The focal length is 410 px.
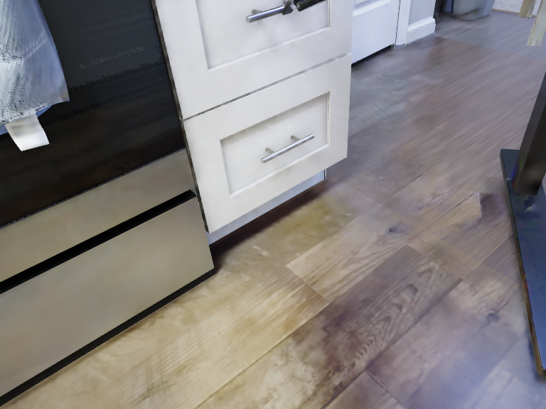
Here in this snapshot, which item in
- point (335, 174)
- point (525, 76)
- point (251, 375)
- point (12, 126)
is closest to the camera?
point (12, 126)

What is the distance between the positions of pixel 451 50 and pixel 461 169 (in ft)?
3.443

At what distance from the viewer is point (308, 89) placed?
91.6cm

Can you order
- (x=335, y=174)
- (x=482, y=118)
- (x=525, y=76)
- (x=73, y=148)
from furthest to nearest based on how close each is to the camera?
(x=525, y=76)
(x=482, y=118)
(x=335, y=174)
(x=73, y=148)

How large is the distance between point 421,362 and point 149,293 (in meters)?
0.566

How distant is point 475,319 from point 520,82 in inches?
49.74

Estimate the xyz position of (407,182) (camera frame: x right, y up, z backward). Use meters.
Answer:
(0.401, 0.064, -1.219)

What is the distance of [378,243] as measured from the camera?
1035 mm

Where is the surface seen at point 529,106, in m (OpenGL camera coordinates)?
(0.953, 0.366, -1.523)

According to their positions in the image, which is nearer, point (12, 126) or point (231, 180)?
point (12, 126)

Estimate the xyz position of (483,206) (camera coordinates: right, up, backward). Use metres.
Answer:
(0.572, -0.007, -1.111)

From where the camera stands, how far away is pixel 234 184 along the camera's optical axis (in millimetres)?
924

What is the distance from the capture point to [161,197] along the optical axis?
30.71 inches

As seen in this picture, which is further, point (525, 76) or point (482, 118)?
point (525, 76)

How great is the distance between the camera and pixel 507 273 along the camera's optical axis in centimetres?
93.3

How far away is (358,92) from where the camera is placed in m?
1.720

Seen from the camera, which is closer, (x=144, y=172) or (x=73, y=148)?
(x=73, y=148)

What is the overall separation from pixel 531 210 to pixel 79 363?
1056 millimetres

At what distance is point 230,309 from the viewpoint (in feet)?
2.992

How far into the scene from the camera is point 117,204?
0.728 metres

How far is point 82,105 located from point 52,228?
212 mm

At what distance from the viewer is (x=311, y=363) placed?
31.39 inches

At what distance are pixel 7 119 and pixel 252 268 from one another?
0.632m
